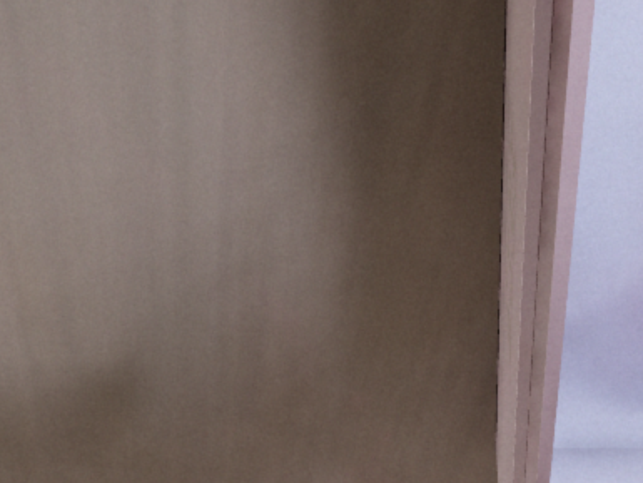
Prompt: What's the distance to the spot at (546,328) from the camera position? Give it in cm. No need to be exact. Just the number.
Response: 13

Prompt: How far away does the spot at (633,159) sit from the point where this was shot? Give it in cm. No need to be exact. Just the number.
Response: 19

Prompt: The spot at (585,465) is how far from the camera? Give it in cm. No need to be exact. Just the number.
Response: 26

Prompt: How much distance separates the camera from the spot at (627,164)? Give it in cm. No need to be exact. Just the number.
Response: 20

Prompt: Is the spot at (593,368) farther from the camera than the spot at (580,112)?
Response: yep

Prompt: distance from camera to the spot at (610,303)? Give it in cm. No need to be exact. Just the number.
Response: 22

